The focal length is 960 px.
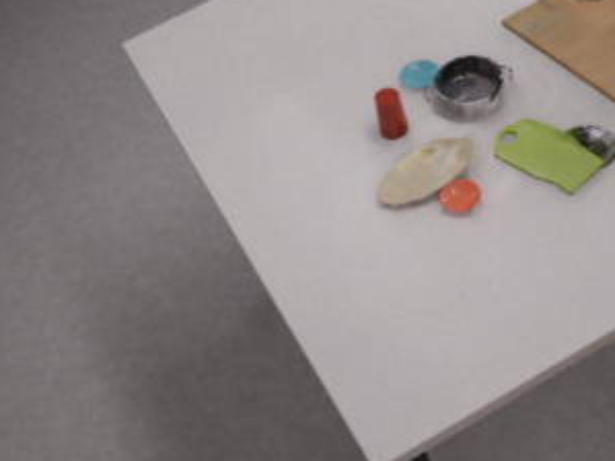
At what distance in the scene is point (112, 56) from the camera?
9.193 feet

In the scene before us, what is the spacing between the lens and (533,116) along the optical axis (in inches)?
51.46

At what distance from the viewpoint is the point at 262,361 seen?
205.9 cm

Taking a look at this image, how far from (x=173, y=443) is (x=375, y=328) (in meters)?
0.95

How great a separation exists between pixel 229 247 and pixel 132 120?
0.56 m

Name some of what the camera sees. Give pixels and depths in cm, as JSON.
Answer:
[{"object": "silver metal pot", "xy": [469, 91], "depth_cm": 136.1}, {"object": "red tapered container", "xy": [389, 101], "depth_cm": 129.5}, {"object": "blue saucer", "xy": [414, 73], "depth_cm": 141.0}, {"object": "flat green slab", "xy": [533, 147], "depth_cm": 126.6}, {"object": "cream oval toy", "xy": [437, 157], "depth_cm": 128.7}]

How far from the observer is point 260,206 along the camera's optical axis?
4.341 feet

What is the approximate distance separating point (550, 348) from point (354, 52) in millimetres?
594

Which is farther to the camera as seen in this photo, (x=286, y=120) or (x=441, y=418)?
(x=286, y=120)

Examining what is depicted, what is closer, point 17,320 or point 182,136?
point 182,136

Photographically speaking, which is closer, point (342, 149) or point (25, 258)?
point (342, 149)

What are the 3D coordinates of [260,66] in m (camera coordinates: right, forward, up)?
(-0.074, 1.498, 0.256)

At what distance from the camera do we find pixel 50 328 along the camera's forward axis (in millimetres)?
2248

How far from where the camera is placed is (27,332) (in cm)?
225.6

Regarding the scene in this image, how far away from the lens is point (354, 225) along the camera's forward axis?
49.82 inches

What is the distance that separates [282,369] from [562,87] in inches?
37.62

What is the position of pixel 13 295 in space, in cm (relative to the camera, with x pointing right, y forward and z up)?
(-70.2, 233.5, -15.4)

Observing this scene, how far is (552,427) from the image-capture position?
1817 mm
